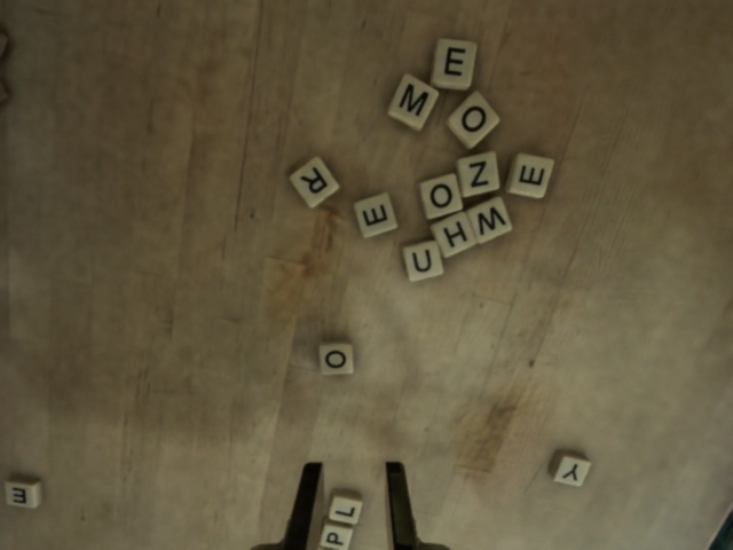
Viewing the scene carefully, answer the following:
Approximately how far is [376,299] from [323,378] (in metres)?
0.059

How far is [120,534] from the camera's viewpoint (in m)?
0.185

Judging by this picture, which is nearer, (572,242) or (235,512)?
(572,242)

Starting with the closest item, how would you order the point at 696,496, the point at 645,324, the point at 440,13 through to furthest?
the point at 440,13, the point at 645,324, the point at 696,496

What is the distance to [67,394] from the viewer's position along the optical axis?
16.6 cm

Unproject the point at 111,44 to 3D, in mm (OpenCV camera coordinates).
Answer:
(-124, -112, 130)

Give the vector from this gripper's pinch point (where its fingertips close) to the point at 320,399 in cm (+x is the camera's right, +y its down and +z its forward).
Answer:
(-2.4, -0.7, 5.6)

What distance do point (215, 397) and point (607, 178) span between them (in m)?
0.253

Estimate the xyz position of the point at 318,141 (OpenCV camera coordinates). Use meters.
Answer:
(-0.024, -0.068, 0.137)

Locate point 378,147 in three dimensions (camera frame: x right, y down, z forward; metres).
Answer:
(0.006, -0.066, 0.138)

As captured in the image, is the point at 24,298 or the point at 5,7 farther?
the point at 24,298

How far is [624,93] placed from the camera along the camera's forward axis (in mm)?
132

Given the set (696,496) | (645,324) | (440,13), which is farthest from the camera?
(696,496)

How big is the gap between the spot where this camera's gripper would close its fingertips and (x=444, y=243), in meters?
0.114

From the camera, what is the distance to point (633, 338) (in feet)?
0.508

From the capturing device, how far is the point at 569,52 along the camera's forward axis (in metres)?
0.129

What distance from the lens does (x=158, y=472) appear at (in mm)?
175

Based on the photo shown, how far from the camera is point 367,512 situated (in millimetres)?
179

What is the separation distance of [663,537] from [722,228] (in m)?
0.206

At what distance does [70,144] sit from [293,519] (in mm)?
202

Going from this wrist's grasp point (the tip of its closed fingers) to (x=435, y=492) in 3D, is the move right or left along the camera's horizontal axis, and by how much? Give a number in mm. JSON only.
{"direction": "right", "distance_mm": 50}

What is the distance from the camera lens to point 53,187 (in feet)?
0.469

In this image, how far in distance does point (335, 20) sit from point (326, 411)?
0.210m

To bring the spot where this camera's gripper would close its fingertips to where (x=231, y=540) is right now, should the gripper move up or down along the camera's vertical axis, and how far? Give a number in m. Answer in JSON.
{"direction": "down", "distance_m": 0.100}

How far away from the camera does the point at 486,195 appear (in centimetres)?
14.1

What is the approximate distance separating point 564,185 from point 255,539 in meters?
0.294

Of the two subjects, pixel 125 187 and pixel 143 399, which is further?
pixel 143 399
